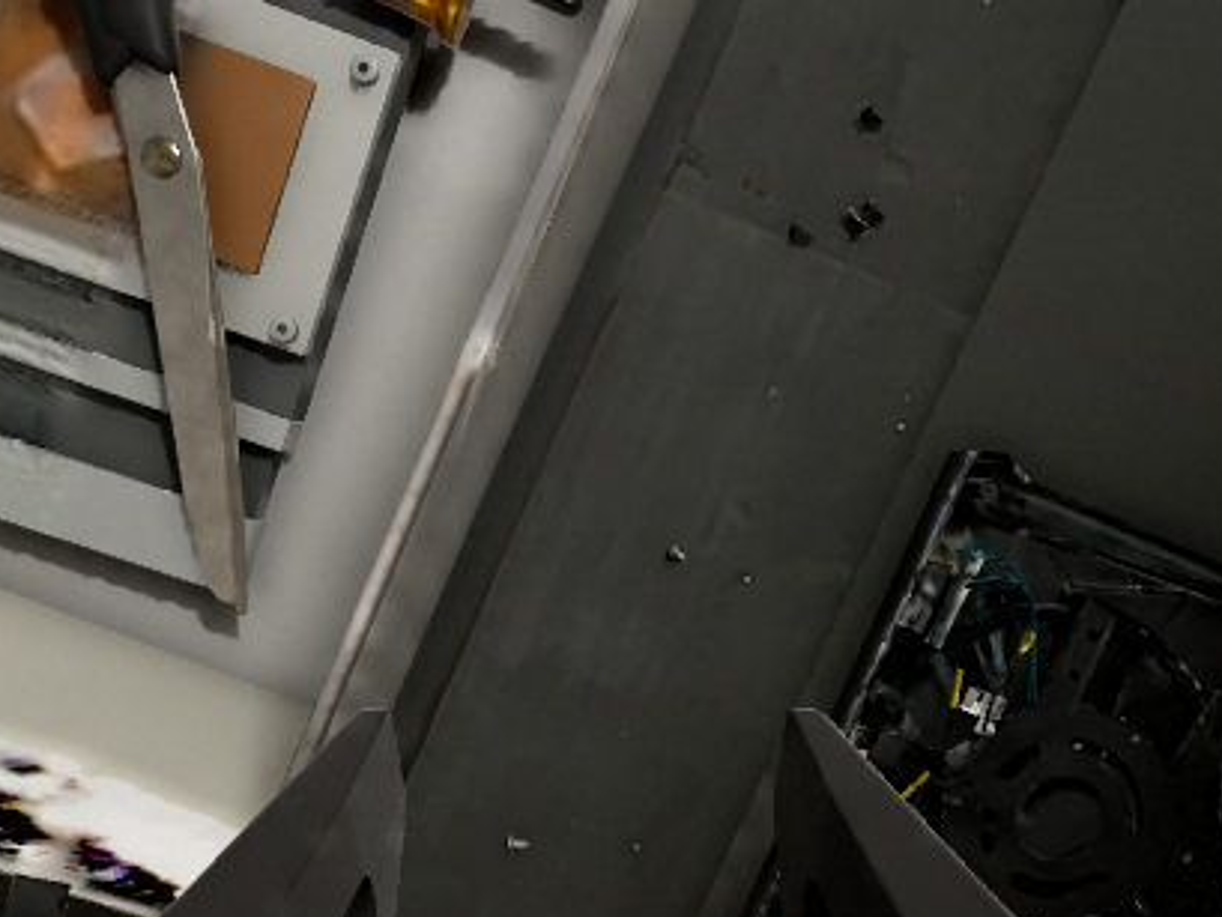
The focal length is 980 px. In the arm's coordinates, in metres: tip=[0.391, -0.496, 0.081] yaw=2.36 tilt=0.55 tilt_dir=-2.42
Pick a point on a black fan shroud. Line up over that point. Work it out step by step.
Black fan shroud: pixel (1139, 810)
Where the gripper would land: (569, 585)
Offset right in the image: about 0.129 m
Offset up in the image: about -0.050 m
Image right, in the arm's axes = (cos(yaw), sin(yaw)) = (cos(2.36), sin(2.36)) = (-0.710, 0.704)
Image up, in the arm's axes = (-sin(yaw), cos(yaw)) = (-0.704, -0.710)
Move = offset right * image right + offset up * image up = 0.129 * (-0.710, 0.704) + (-0.050) * (-0.704, -0.710) = (-0.056, 0.126) m
Target = tip + move = (0.391, -0.496) + (-0.056, 0.126) = (0.335, -0.370) m
Length of the move = sqrt((-0.056)^2 + 0.126^2) = 0.138 m
Lined up before moving (within 0.02 m)? 0.138 >= 0.02, so no
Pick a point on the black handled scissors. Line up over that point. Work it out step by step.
Black handled scissors: pixel (144, 46)
Where the gripper would land: (569, 585)
Offset right in the image: about -0.078 m
Offset up in the image: about 0.104 m
Image right, in the arm's axes = (cos(yaw), sin(yaw)) = (cos(2.36), sin(2.36)) = (-0.710, 0.704)
Image up, in the arm's axes = (-sin(yaw), cos(yaw)) = (-0.704, -0.710)
Move = offset right * image right + offset up * image up = -0.078 * (-0.710, 0.704) + 0.104 * (-0.704, -0.710) = (-0.018, -0.129) m
Target = tip + move = (0.391, -0.496) + (-0.018, -0.129) = (0.373, -0.625) m
Length of the move = sqrt((-0.018)^2 + (-0.129)^2) = 0.130 m
Lined up before moving (within 0.02 m)? 0.130 >= 0.02, so no
